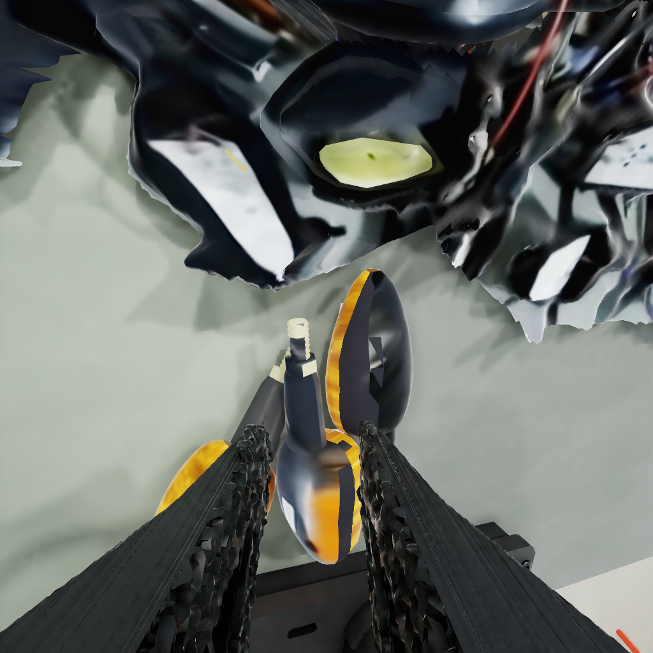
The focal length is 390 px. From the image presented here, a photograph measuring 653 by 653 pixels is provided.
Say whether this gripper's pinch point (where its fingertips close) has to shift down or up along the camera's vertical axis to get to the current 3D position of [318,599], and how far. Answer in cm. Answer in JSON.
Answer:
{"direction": "down", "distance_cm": 10.1}

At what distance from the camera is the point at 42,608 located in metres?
0.04

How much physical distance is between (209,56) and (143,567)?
149 millimetres

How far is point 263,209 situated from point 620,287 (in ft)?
0.78

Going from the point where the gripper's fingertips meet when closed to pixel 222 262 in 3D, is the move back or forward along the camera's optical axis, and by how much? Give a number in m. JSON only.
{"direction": "forward", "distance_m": 0.027}

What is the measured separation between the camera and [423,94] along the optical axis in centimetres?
14.7

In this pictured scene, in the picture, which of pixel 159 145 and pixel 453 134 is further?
pixel 453 134

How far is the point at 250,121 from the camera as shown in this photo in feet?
0.46

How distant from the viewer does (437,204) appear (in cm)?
16.3

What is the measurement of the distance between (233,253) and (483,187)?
117 mm

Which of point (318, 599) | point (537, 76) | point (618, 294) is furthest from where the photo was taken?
point (618, 294)

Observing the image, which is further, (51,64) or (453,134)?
(453,134)

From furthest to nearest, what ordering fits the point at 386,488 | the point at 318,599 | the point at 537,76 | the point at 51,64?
the point at 318,599 → the point at 537,76 → the point at 51,64 → the point at 386,488

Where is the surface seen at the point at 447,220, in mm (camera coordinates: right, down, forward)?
(49, -43, 156)

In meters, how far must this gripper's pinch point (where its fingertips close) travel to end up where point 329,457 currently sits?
0.06

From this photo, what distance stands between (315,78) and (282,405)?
0.402 ft

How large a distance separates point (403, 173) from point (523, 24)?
5.5cm

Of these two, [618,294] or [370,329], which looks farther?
[618,294]

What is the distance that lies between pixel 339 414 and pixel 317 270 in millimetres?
65

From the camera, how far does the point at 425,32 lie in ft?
0.35

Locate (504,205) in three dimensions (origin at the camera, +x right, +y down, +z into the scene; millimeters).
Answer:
(79, -54, 171)

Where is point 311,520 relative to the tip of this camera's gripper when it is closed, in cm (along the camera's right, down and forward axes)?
(-0.3, 4.9, 6.1)

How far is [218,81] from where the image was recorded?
132mm

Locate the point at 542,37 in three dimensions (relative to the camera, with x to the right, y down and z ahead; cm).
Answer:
(8.0, -10.6, 14.2)

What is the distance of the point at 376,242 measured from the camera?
0.576ft

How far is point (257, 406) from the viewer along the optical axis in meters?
0.17

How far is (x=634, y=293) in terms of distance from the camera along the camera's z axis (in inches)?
10.26
